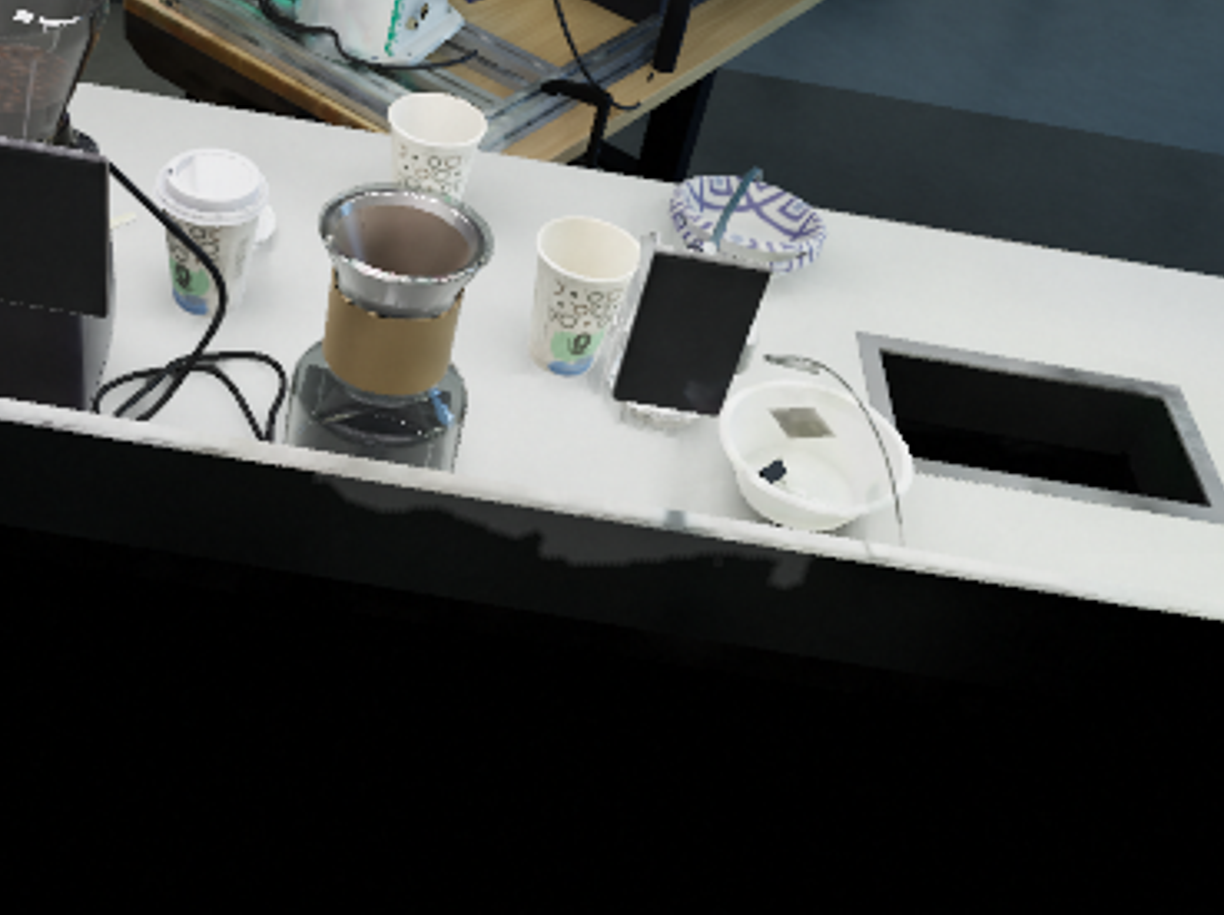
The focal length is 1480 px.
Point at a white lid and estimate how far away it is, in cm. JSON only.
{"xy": [197, 183], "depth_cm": 117.9}
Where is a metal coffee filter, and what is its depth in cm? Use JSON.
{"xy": [383, 230], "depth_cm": 100.7}
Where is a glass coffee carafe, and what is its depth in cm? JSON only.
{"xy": [366, 399], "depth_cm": 101.0}
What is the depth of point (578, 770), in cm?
119.6
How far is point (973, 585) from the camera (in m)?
1.007
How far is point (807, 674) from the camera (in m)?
1.106
